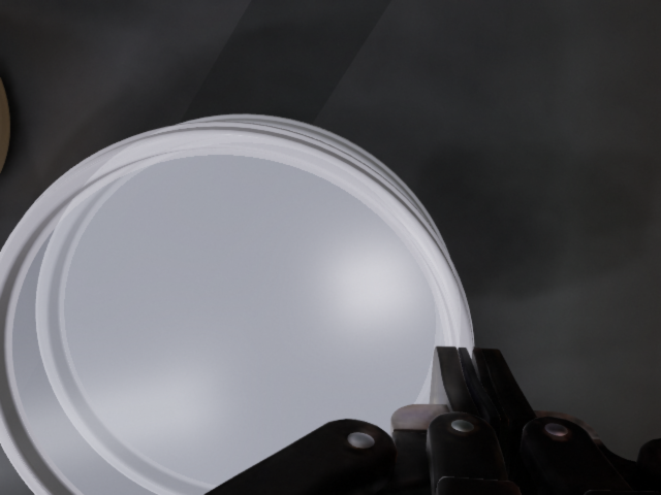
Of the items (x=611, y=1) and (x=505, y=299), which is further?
(x=505, y=299)

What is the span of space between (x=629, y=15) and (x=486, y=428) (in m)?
0.116

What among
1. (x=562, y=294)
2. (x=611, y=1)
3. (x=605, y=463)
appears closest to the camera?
(x=605, y=463)

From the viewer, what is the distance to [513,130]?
18.2cm

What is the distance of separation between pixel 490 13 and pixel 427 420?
0.104 m

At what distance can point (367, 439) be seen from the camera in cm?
11.4

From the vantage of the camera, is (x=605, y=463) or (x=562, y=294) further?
(x=562, y=294)

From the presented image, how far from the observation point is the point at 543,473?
11.2 centimetres

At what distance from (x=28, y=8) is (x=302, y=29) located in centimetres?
7.0

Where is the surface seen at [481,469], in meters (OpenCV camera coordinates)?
(0.024, 0.035, 0.107)

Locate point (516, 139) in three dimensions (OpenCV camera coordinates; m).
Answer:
(0.049, -0.029, 0.183)

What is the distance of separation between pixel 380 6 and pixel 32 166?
0.337 ft

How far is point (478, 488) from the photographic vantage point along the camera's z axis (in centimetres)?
9.5

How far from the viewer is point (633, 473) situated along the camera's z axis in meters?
0.119

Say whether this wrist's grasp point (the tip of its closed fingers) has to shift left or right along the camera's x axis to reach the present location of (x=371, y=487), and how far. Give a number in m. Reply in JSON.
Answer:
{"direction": "left", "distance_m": 0.025}

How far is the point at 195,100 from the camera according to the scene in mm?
182

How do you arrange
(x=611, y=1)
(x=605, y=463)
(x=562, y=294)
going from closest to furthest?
1. (x=605, y=463)
2. (x=611, y=1)
3. (x=562, y=294)

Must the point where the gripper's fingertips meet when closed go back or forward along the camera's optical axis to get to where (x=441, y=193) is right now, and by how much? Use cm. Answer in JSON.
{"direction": "forward", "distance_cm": 2.0}

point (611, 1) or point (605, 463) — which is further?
point (611, 1)

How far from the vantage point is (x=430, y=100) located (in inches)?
7.10

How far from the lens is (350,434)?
0.115 meters

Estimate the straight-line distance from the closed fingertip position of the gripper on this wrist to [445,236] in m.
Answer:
0.042

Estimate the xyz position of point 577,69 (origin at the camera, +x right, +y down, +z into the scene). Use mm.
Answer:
(64, -46, 177)

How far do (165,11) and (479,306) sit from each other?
116 mm

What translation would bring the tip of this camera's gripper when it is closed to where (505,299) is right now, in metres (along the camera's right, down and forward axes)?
(0.018, -0.017, 0.028)

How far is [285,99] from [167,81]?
31 mm

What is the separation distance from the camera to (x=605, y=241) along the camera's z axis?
0.622 ft
